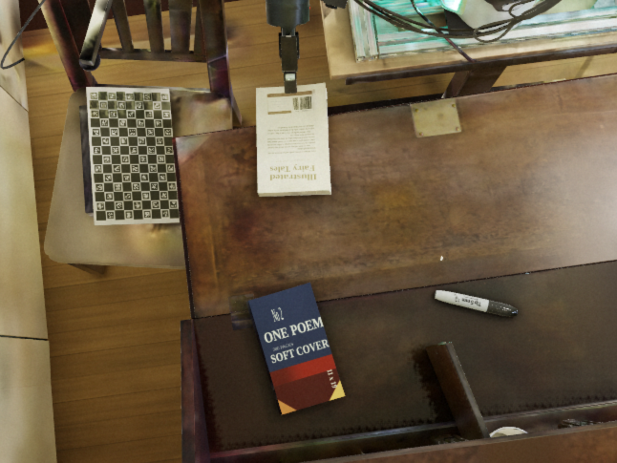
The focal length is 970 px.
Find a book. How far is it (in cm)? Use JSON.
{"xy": [285, 325], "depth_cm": 159.5}
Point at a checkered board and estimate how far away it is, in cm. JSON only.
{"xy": [140, 126], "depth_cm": 203.5}
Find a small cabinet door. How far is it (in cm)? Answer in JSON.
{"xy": [460, 404], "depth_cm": 144.7}
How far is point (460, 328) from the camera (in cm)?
160.8
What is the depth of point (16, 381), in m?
2.130
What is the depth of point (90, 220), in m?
2.032
